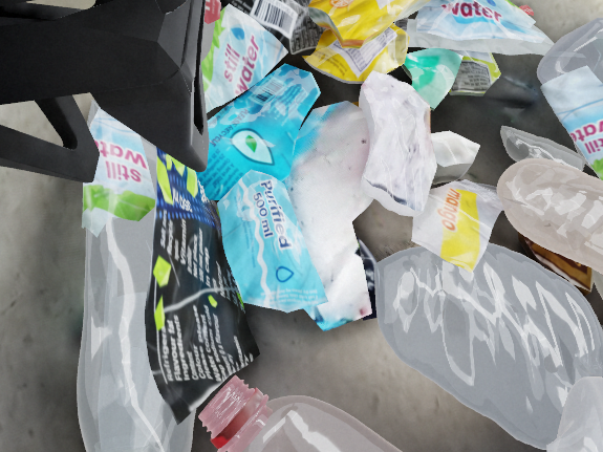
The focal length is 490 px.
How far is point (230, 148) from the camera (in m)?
0.275
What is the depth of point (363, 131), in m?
0.292
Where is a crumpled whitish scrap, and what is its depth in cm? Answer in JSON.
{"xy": [387, 173], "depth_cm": 27.4}
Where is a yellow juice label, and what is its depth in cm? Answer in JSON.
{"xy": [385, 4], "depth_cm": 29.3}
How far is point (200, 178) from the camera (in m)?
0.267
